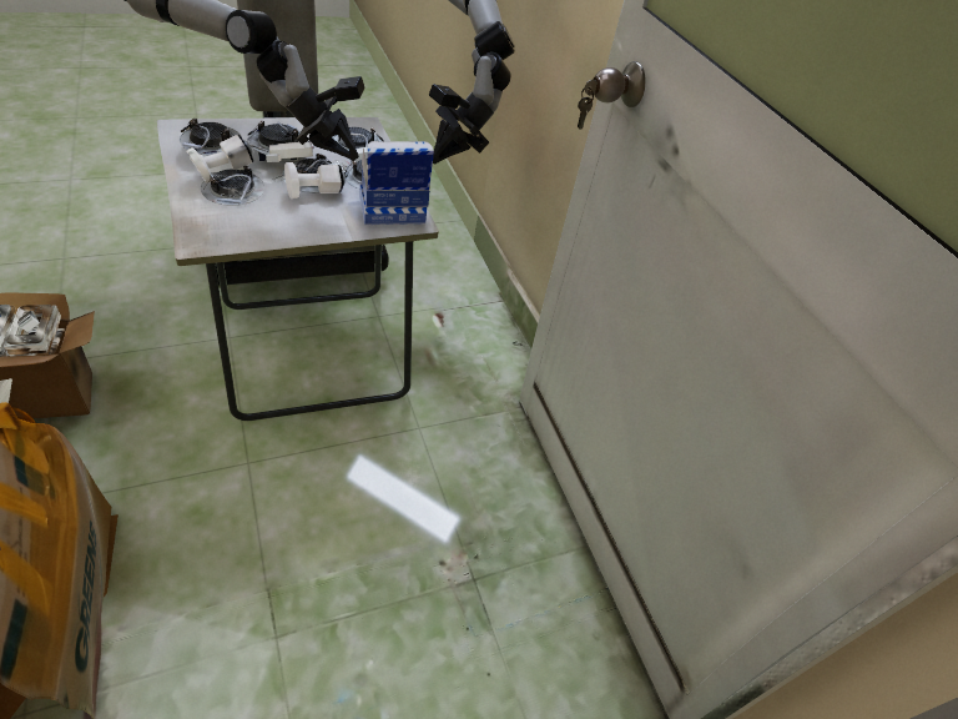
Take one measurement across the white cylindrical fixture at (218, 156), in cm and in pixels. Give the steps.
Physical size ≈ 11.2 cm
Edges: (196, 167), (249, 143)
Size in pixels = √((249 - 196)² + (167 - 143)²) = 58 px
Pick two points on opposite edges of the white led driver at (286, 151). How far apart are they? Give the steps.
Physical size ≈ 8.5 cm
Edges: (269, 153), (313, 149)
Size in pixels = √((313 - 269)² + (153 - 149)²) = 44 px
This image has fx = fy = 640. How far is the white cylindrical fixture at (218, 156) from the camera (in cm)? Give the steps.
Distance from the camera = focal length × physical size / size in pixels = 640 × 11.2 / 58 = 123.6 cm
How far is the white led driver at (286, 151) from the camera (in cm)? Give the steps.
Distance from the camera = focal length × physical size / size in pixels = 640 × 8.5 / 44 = 123.6 cm
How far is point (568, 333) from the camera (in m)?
1.348
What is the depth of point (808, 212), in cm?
72.5
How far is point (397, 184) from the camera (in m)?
1.189
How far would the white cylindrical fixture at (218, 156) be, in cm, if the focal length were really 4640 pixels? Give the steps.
Distance from the camera = focal length × physical size / size in pixels = 4640 × 11.2 / 58 = 896.0 cm
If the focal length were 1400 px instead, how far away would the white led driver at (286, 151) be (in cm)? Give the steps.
Distance from the camera = focal length × physical size / size in pixels = 1400 × 8.5 / 44 = 270.5 cm
